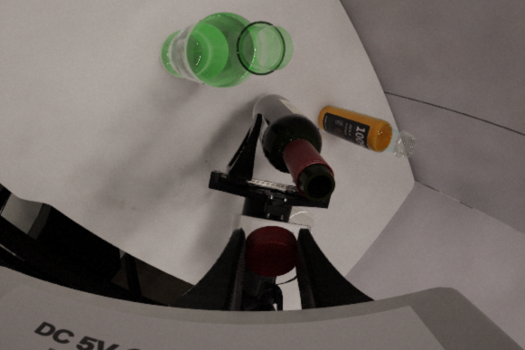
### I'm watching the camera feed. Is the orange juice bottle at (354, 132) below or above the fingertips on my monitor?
above

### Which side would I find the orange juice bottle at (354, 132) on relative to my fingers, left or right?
right

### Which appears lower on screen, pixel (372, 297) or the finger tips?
pixel (372, 297)

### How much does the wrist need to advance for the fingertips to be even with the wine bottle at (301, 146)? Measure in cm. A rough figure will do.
10 cm

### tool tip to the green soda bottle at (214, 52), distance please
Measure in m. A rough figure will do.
0.12 m

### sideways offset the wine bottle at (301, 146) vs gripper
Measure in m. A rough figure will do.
right: 0.03 m

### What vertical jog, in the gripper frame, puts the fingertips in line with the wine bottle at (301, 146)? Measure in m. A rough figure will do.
up: 0.02 m

